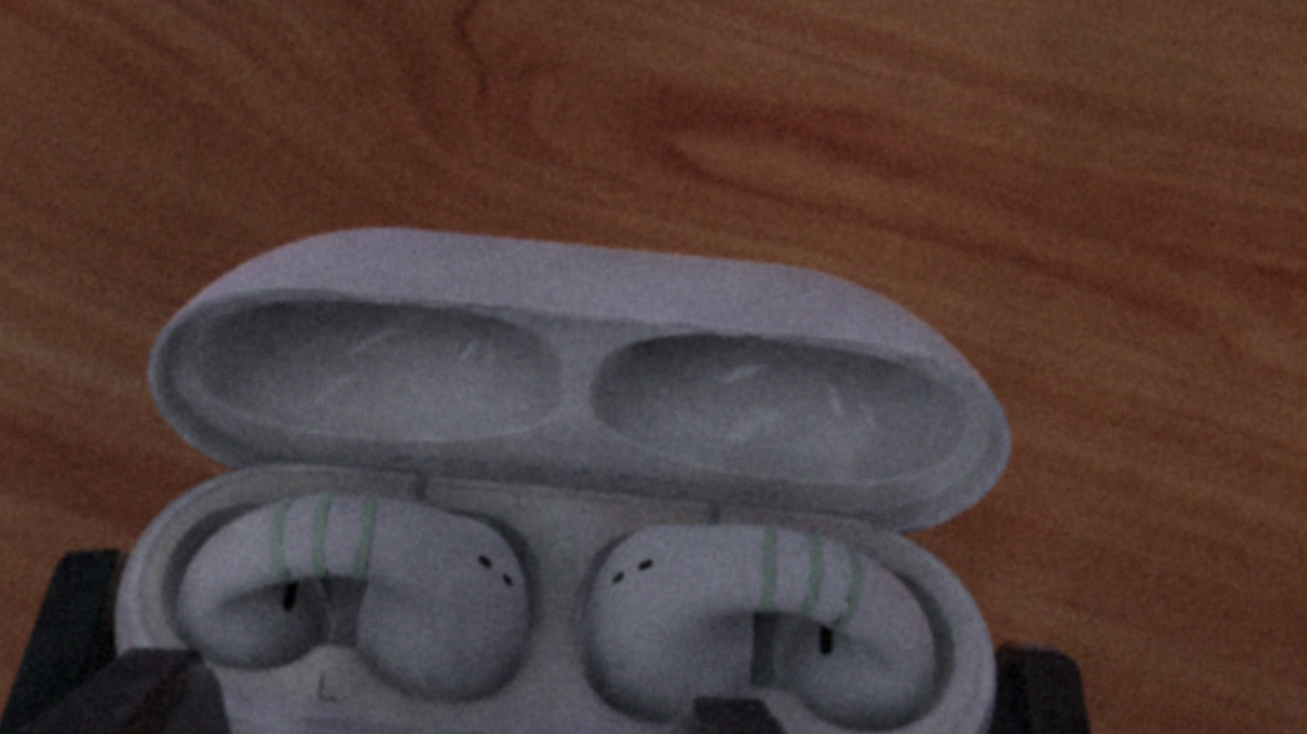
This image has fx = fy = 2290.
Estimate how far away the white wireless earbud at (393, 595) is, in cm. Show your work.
Physical span ≈ 2.6 cm
Edge pixels: (190, 564), (527, 617)
Apparent span = sqrt((527 - 190)^2 + (617 - 564)^2) = 341 px
Depth = focal length * physical span / apparent span = 2290 * 2.6 / 341 = 17.5 cm
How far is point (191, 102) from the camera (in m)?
0.43
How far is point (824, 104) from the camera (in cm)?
42.3
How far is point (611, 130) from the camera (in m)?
0.42
